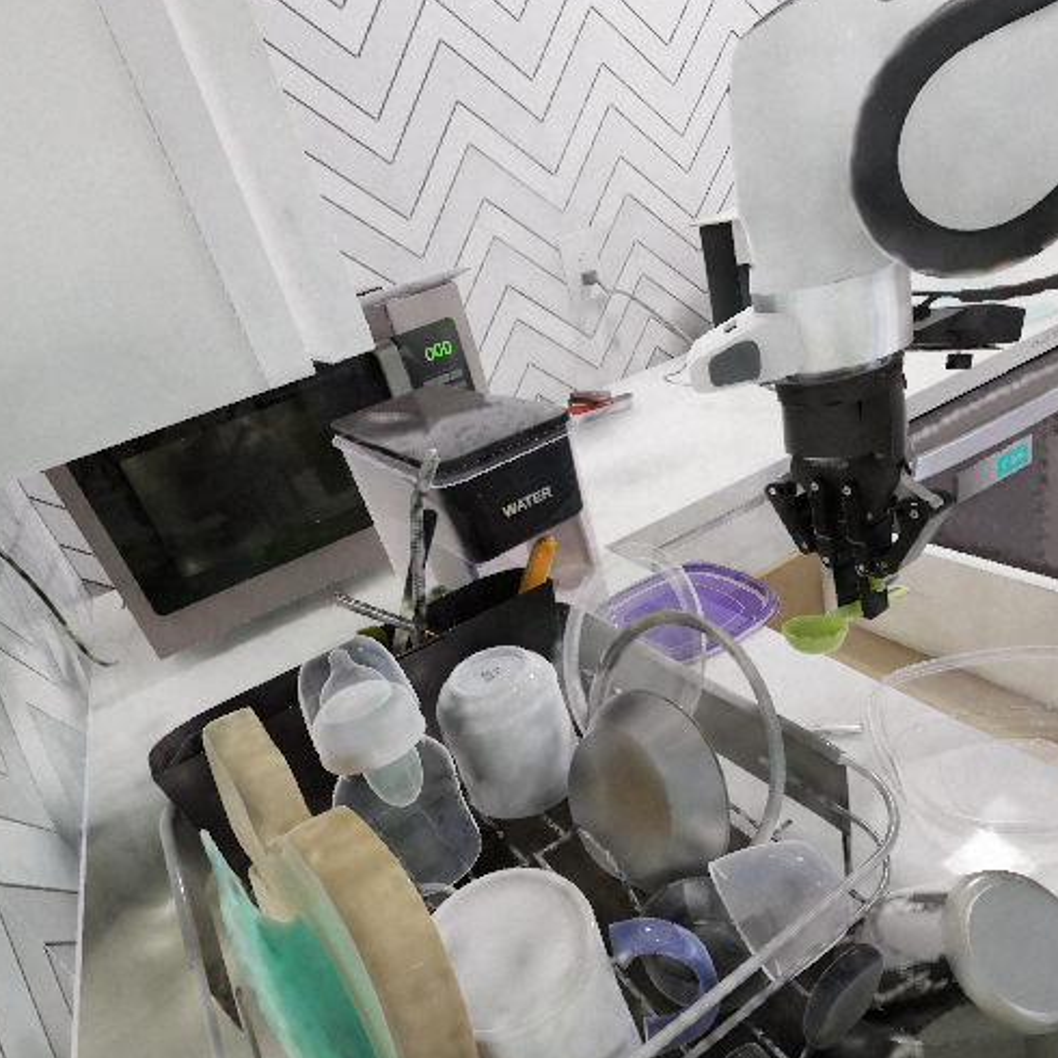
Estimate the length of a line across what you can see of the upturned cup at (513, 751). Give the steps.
Physical size ~ 11.3 cm
Edge pixels: (482, 650), (533, 813)
Apparent size = sqrt((533 - 482)**2 + (813 - 650)**2) = 171 px
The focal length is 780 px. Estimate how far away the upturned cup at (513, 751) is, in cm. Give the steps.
Depth = focal length * physical size / apparent size = 780 * 11.3 / 171 = 51.5 cm
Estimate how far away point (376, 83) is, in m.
1.291
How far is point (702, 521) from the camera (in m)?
1.058
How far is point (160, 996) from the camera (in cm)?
54.8
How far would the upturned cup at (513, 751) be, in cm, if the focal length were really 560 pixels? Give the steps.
Depth = focal length * physical size / apparent size = 560 * 11.3 / 171 = 37.0 cm
